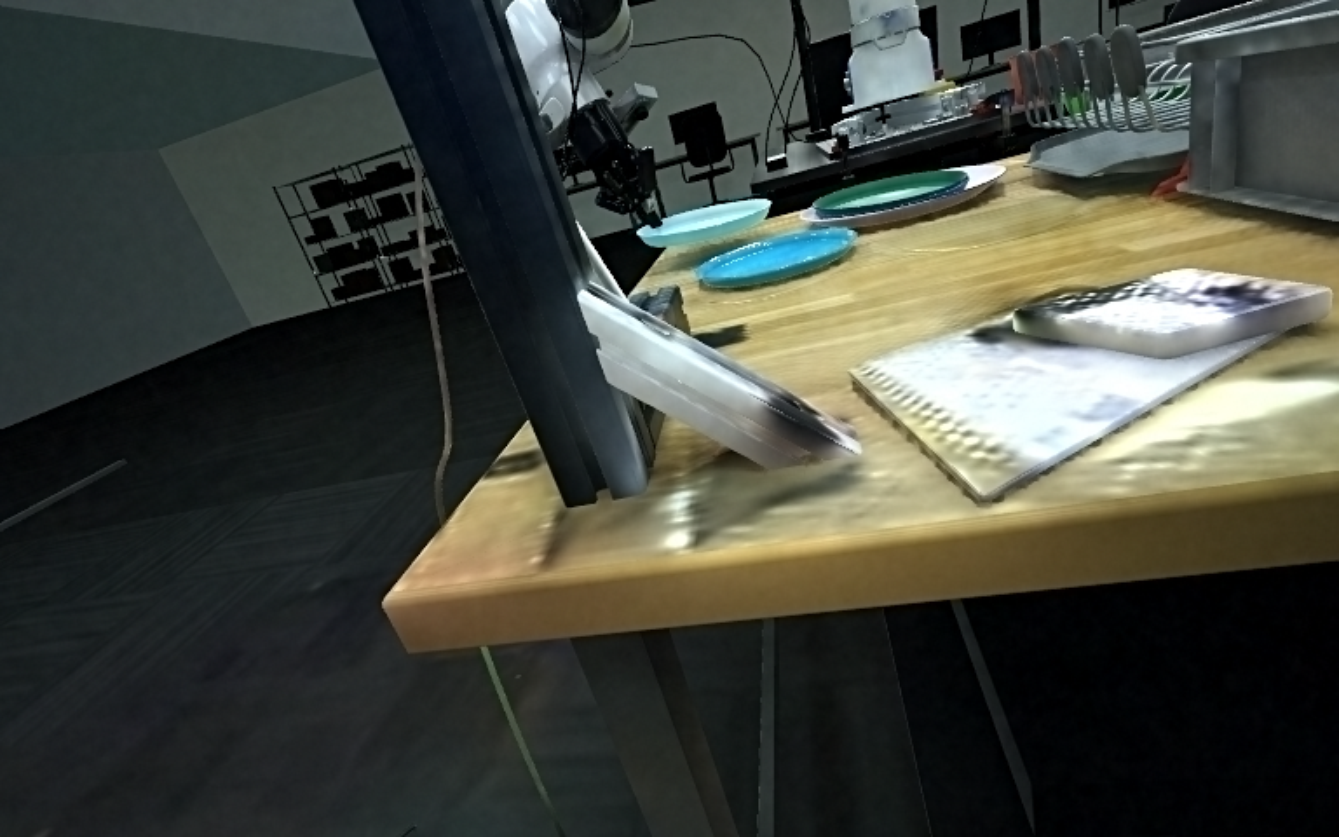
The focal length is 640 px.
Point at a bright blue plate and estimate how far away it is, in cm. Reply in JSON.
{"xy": [811, 243], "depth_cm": 75.0}
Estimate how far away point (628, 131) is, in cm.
99.0
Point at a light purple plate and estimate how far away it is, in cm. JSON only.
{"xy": [977, 178], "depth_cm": 81.4}
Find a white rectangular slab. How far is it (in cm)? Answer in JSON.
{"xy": [1012, 401], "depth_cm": 28.9}
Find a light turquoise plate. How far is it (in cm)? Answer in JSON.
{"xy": [727, 213], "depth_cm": 94.4}
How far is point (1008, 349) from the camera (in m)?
0.339
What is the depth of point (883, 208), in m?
0.740
